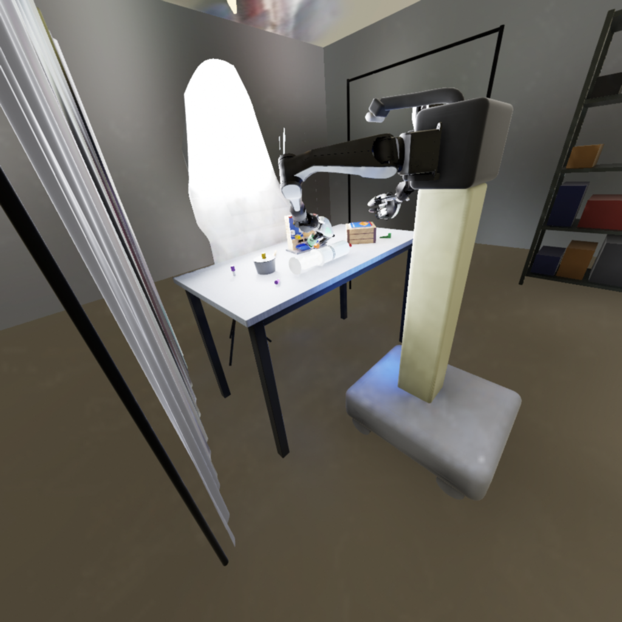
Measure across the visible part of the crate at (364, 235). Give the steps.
Actual size ≈ 15.6 cm
Edge pixels: (345, 234), (375, 232)
Size in pixels = √((375 − 345)² + (234 − 232)²) = 30 px
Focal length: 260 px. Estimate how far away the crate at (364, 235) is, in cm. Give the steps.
Depth = focal length × actual size / size in pixels = 260 × 15.6 / 30 = 135.2 cm
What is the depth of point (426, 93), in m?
0.736
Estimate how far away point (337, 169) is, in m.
0.705
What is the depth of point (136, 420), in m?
0.518
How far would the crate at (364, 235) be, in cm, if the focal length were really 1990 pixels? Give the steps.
Depth = focal length × actual size / size in pixels = 1990 × 15.6 / 30 = 1034.8 cm
